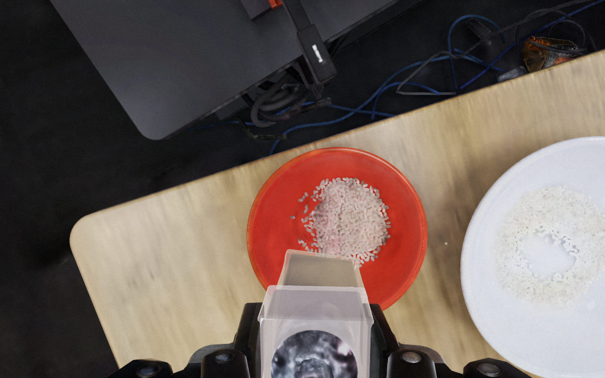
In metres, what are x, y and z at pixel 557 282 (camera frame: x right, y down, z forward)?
(0.185, 0.068, 0.316)

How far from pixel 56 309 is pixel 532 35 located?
1397 millimetres

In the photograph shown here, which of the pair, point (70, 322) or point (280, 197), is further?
point (70, 322)

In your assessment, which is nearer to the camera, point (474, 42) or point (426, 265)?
point (426, 265)

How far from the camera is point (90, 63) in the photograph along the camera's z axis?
106.4cm

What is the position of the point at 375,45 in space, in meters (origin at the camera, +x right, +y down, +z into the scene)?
(0.179, -0.351, 1.061)

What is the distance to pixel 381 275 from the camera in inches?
11.48

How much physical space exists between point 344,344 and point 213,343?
0.217 metres

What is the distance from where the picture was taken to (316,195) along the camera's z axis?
30.9 cm

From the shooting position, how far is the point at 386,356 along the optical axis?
0.123 m

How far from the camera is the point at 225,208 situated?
1.033 feet

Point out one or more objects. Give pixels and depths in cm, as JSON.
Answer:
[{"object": "rice", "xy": [502, 247], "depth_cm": 31.2}, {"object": "white grains", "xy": [377, 232], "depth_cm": 29.7}, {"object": "white bowl", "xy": [529, 339], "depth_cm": 29.8}]

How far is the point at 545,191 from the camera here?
30.4 cm

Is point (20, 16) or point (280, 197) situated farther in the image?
point (20, 16)

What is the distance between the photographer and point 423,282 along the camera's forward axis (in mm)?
323

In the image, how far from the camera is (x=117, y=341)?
1.076ft

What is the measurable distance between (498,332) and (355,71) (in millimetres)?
872

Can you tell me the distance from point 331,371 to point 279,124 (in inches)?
38.43
